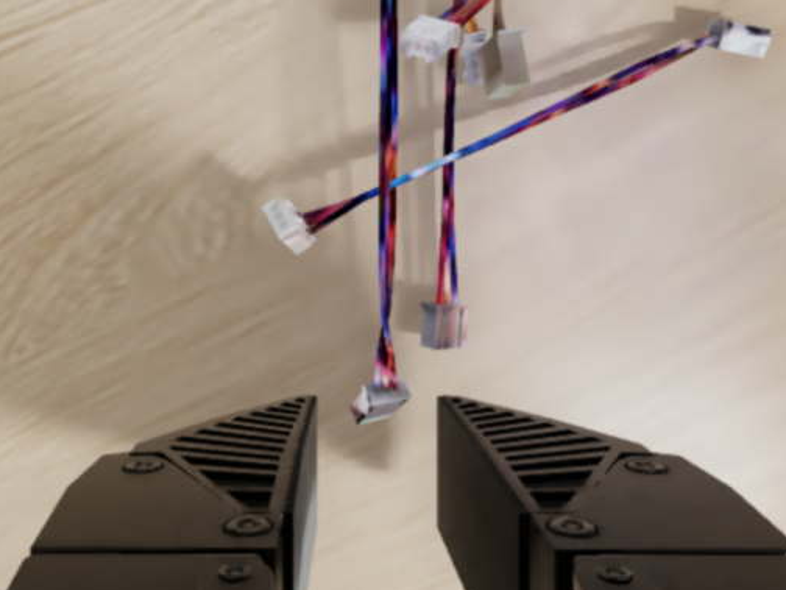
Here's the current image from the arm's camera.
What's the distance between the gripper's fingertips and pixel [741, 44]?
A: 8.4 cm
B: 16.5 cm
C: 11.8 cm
C
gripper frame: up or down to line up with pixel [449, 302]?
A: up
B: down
A
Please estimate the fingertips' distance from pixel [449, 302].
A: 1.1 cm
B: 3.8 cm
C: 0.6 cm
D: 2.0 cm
B
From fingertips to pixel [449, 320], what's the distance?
3.4 cm
